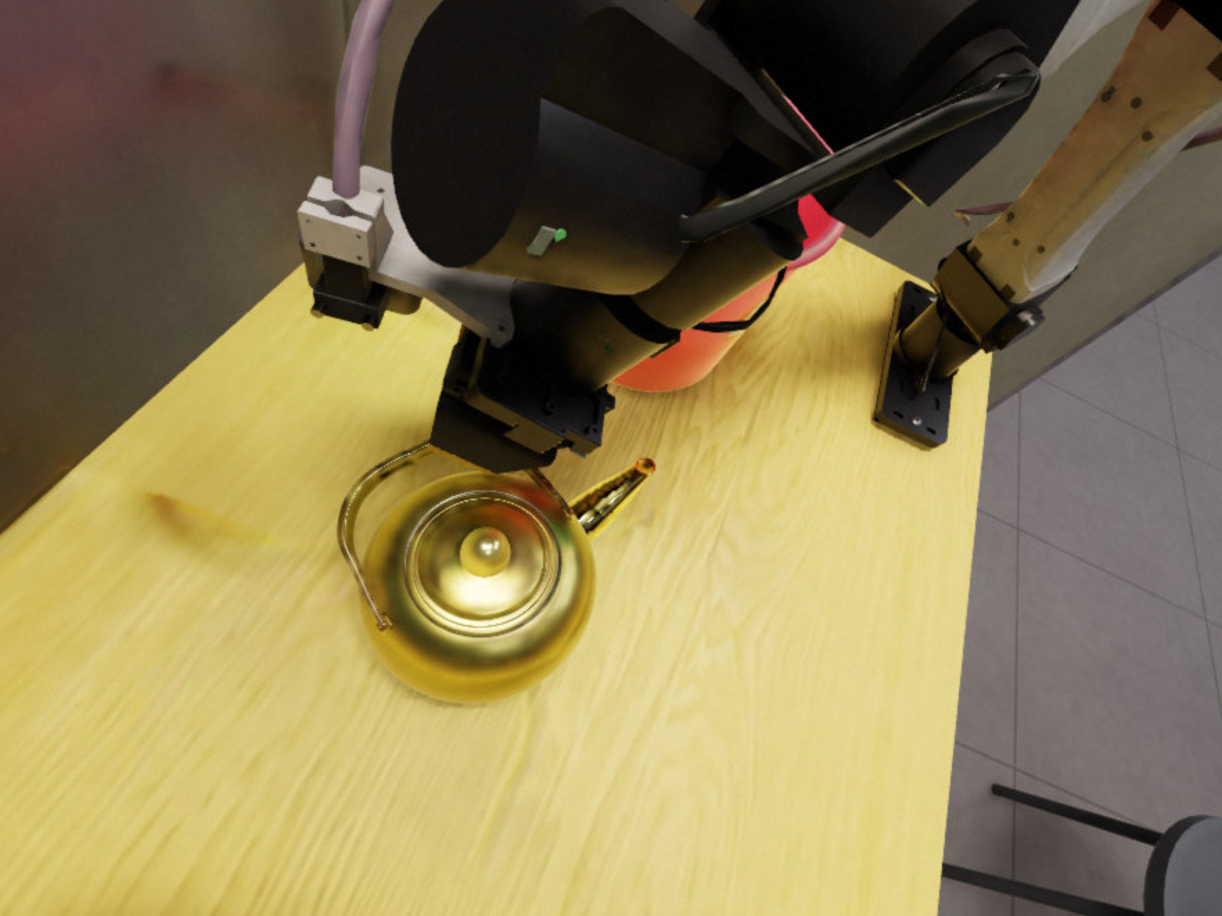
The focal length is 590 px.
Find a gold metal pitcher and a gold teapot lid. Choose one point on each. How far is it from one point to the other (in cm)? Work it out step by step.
Gold metal pitcher: pixel (538, 638), depth ≈ 30.3 cm
Gold teapot lid: pixel (460, 581), depth ≈ 29.3 cm
Gap in the image plane ≈ 4.8 cm
Depth gap = 30.3 − 29.3 = 1.0 cm
Distance = √(gap in the image plane² + depth gap²) = √(4.8² + 1.0²) = 4.9 cm
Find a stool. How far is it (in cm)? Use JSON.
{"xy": [1186, 913], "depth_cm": 72.0}
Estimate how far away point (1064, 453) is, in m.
1.746
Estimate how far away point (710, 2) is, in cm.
17.7
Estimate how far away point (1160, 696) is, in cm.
144.4
